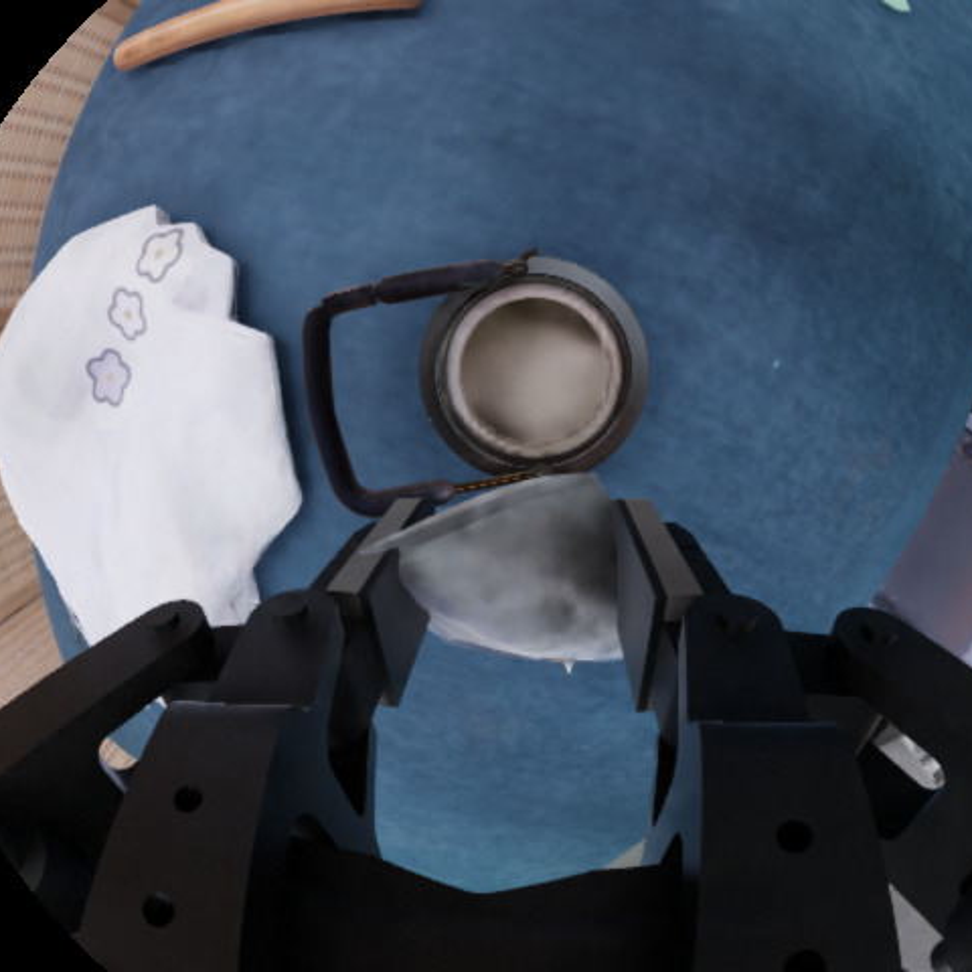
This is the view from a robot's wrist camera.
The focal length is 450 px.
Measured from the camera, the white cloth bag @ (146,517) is 0.180 meters away.
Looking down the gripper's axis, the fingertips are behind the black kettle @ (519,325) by 0.123 meters.
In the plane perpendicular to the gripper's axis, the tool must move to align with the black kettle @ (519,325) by 0.007 meters left and 0.044 meters up.
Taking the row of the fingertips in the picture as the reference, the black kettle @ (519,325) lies above it.
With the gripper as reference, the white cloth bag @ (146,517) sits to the left.
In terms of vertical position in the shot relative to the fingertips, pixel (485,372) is further up.
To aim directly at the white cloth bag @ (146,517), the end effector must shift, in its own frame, down.
